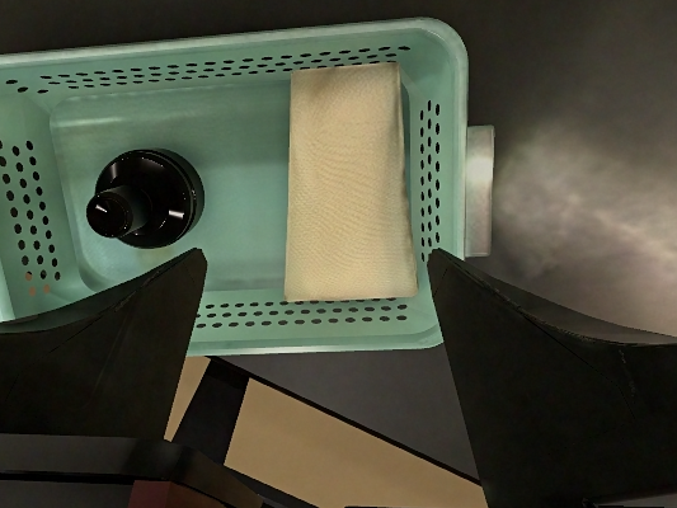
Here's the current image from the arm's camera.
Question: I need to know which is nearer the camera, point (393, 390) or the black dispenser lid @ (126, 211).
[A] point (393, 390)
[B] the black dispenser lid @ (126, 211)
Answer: [B]

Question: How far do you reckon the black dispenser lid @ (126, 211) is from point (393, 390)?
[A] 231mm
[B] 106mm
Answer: [A]

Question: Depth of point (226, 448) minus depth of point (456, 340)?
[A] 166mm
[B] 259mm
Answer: [B]

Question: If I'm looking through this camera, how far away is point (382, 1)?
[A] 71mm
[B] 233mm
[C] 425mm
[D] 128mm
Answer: [B]

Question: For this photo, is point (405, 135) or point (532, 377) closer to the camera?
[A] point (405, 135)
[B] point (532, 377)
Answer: [B]

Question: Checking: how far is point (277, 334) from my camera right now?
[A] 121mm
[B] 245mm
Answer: [B]

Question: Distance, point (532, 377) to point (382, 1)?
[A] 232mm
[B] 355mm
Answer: [A]

